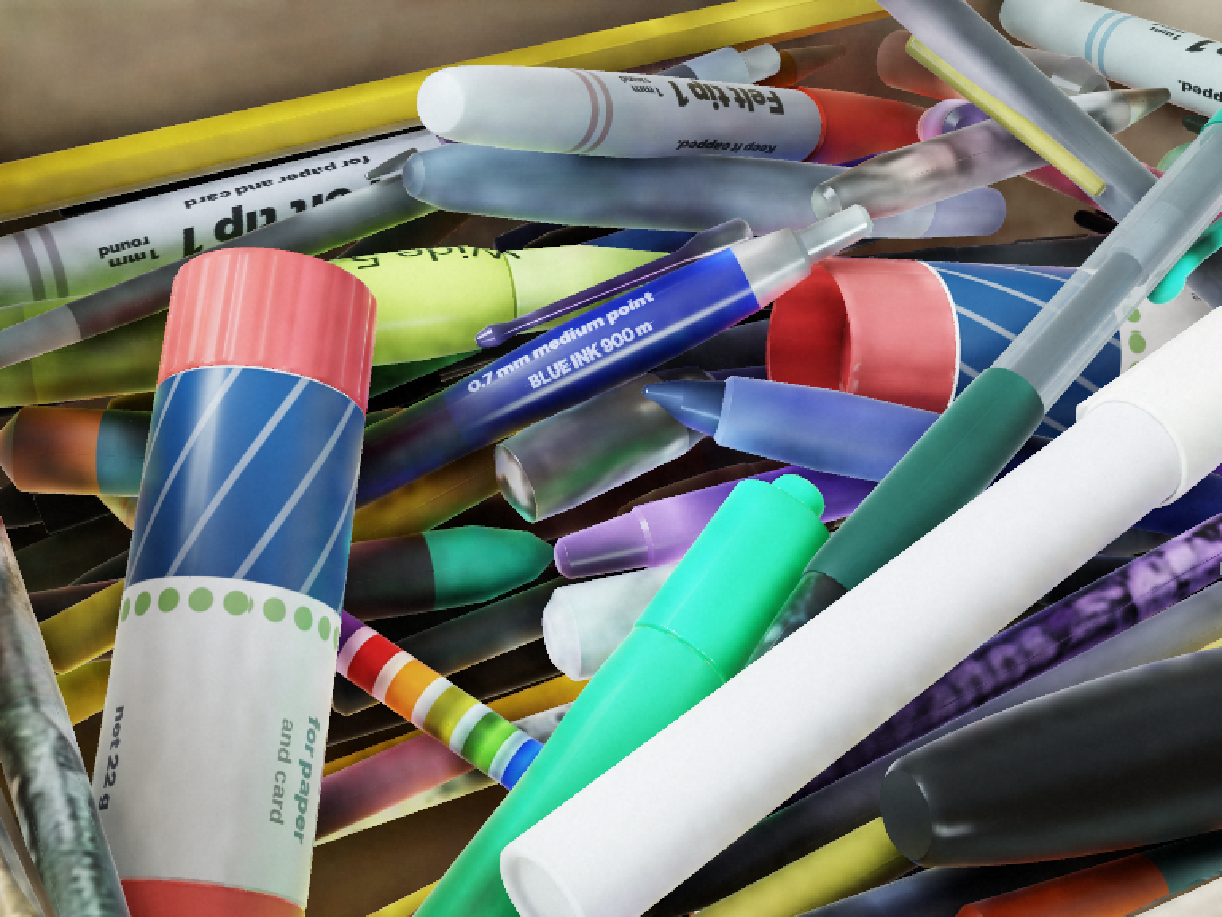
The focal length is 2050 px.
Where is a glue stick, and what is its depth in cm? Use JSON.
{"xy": [269, 366], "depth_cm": 24.8}
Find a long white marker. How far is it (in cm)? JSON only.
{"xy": [887, 666], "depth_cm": 23.0}
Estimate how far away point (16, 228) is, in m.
0.304
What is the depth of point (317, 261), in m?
0.255
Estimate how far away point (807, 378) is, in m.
0.301
